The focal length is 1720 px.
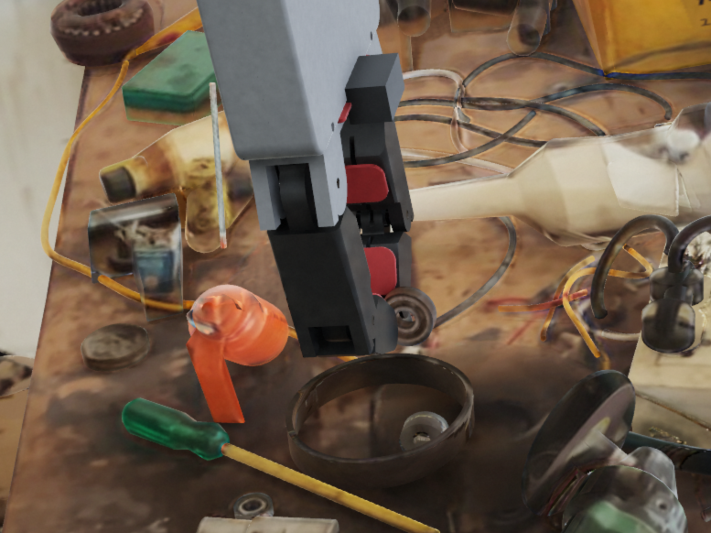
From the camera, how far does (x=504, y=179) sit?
1.229 m

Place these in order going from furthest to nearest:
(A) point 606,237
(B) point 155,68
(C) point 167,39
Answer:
(C) point 167,39 → (B) point 155,68 → (A) point 606,237

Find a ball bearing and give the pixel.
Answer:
(398, 300)

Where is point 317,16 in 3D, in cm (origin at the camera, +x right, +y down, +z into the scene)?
(-1.9, -13.0, 89.2)

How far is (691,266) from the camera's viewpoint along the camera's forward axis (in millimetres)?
1083

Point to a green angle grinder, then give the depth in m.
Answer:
(623, 510), 0.910 m

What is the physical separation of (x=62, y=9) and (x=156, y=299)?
532 mm

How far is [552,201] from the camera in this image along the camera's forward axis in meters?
1.177

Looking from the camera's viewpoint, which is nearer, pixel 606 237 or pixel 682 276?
pixel 682 276

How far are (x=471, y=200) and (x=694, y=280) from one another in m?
0.222

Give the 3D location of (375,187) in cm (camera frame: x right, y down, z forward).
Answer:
(1.2, -4.8, 103.8)

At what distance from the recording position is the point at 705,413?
3.404 ft

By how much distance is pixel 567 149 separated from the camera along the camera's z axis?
3.894ft

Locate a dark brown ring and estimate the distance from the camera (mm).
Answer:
[371, 473], 1039 mm

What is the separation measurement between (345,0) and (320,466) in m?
0.288

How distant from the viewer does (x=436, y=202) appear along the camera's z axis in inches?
49.31

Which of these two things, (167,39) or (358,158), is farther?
(167,39)

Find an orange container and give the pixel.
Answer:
(241, 329)

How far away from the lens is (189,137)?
4.626 feet

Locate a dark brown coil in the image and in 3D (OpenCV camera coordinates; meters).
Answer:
(114,38), at (-0.232, -0.220, 1.666)

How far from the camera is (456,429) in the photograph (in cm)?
105.0

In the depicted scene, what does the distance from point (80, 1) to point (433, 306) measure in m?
0.794
